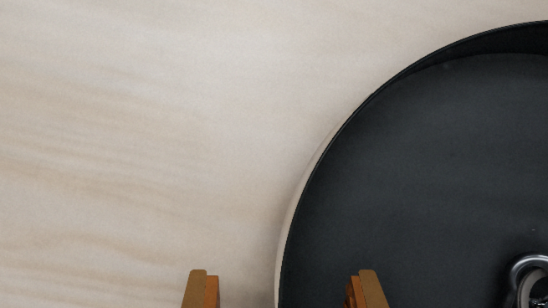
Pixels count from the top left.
Determine the left-right offset of point <434, 171> from the fingertips. Round it.
5 centimeters to the right

Find the depth of the silver carabiner clip seen at <542, 259>. Round it.
14 centimeters

The silver carabiner clip seen at <542, 259>, left of the hand or right of it?
right

Euclidean distance, fingertips → point <306, 114>? Round it.
6 centimeters

How far does the TCP still need to travel forward to reach the level of point <434, 171>? Round it.
4 centimeters

